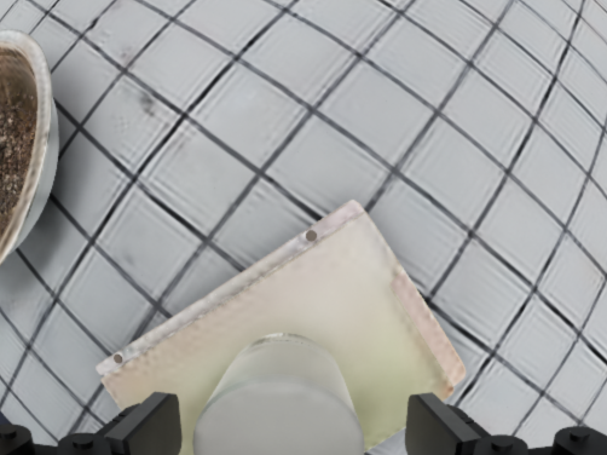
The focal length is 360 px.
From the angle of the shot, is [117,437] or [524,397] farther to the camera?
[524,397]

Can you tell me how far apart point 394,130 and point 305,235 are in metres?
0.066

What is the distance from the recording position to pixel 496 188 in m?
0.156

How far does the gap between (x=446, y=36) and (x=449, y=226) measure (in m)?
0.102

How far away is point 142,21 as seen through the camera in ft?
0.526

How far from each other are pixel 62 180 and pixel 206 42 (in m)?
0.103

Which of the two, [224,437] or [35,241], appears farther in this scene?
[35,241]

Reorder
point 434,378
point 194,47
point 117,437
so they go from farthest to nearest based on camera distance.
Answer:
point 194,47 > point 434,378 > point 117,437

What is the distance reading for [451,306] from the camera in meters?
0.152

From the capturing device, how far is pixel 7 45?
117mm

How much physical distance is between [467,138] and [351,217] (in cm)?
7.3

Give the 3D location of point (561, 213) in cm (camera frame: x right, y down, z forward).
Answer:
(13.8, -0.6, 15.6)

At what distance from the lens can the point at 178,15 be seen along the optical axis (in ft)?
0.527

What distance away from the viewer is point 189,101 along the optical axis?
6.18 inches

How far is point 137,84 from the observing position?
15.7cm

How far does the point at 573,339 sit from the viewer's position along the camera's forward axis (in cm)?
15.2

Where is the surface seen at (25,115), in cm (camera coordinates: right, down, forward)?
(-15.1, -5.9, 14.6)
